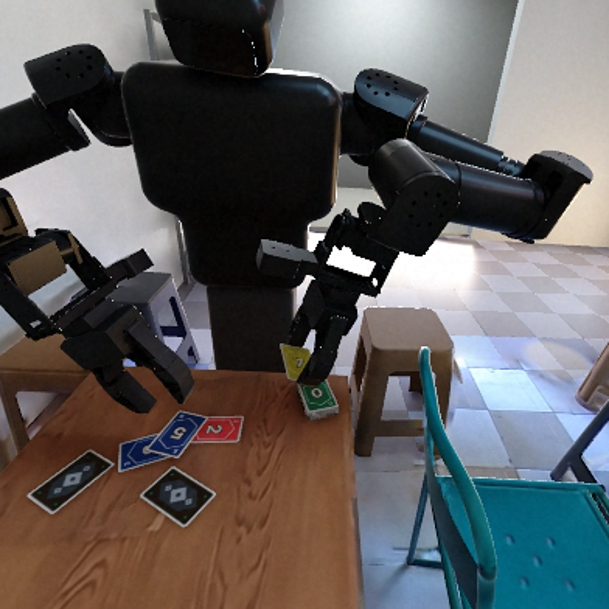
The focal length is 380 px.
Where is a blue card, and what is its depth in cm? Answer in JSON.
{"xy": [185, 423], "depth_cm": 60.3}
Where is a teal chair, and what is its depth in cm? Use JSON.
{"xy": [555, 536], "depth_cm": 76.0}
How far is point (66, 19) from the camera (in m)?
1.334
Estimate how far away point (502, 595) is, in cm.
66.4
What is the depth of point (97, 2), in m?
1.505
